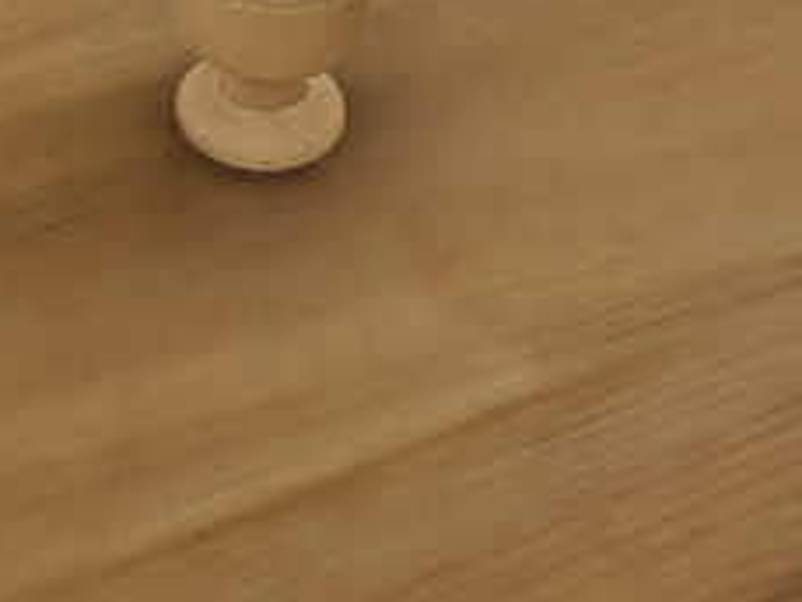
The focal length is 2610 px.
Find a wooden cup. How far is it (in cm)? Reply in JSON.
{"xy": [257, 29], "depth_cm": 59.2}
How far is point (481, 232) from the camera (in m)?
0.618
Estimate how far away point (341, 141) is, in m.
0.638
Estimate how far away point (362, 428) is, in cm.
57.4
